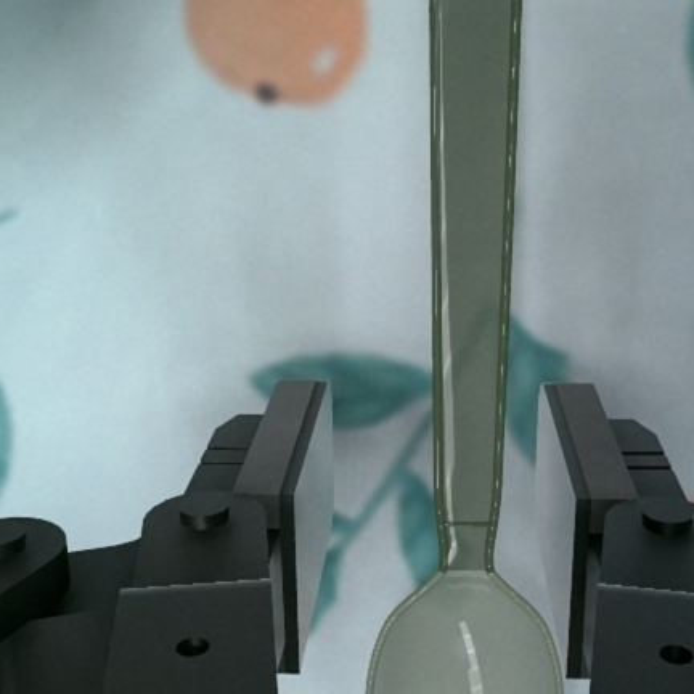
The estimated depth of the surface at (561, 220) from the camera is 0.166 m.
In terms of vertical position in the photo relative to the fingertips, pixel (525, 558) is further down.
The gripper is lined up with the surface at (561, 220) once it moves 0.018 m right and 0.028 m up.
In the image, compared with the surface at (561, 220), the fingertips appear lower.
